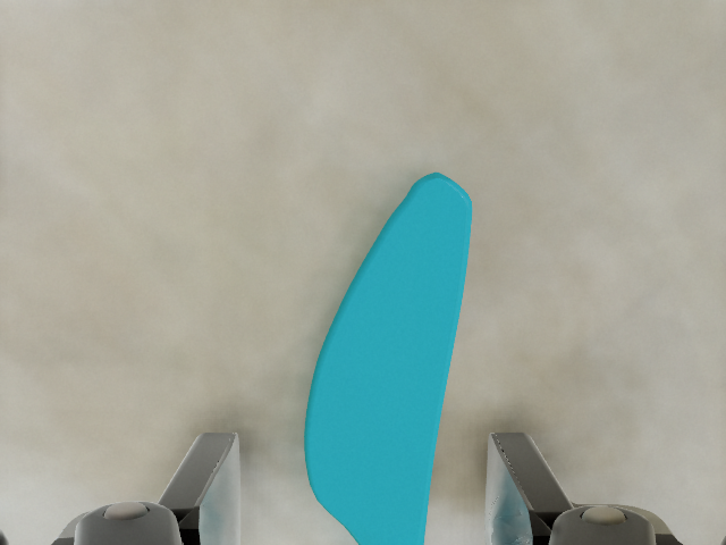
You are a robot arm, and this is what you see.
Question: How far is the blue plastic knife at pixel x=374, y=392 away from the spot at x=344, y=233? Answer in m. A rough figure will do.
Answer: About 0.03 meters.

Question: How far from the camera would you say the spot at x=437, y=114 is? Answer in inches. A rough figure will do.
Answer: It's about 5 inches away.

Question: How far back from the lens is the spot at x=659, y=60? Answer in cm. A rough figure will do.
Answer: The depth is 12 centimeters.

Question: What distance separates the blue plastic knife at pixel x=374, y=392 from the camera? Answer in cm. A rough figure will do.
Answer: Roughly 14 centimeters from the viewpoint.

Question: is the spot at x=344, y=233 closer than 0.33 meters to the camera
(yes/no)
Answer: yes

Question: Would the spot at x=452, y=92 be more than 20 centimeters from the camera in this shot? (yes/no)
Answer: no

